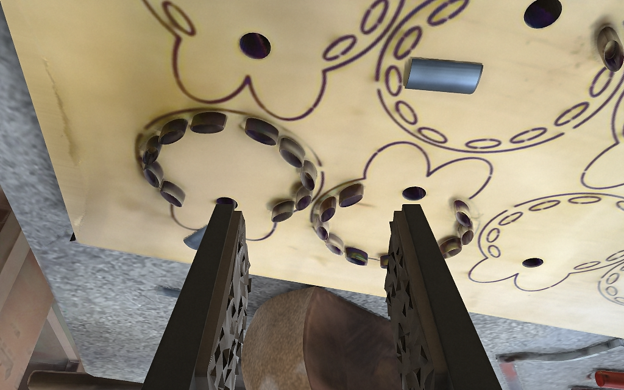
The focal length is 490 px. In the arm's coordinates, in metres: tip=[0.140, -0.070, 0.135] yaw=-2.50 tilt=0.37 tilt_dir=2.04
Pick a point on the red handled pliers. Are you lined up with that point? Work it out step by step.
Red handled pliers: at (610, 381)
Spot straight below the gripper: (332, 51)
Gap right in the image ≈ 0.256 m
Gap up in the image ≈ -0.340 m
Image right, in the arm's axes = (cos(yaw), sin(yaw)) = (cos(-2.50), sin(-2.50)) = (-0.801, -0.598)
Image up, in the arm's axes = (-sin(yaw), cos(yaw)) = (0.598, -0.801)
Move = gap right * image right + gap up * image up = 0.256 * (-0.801, -0.598) + (-0.340) * (0.598, -0.801) = (-0.408, 0.119) m
Target = tip + move = (0.140, -0.070) + (-0.408, 0.119) = (-0.268, 0.049) m
Distance to move = sqrt((-0.408)^2 + 0.119^2) = 0.425 m
Lined up (within 0.02 m)? 0.425 >= 0.02, so no
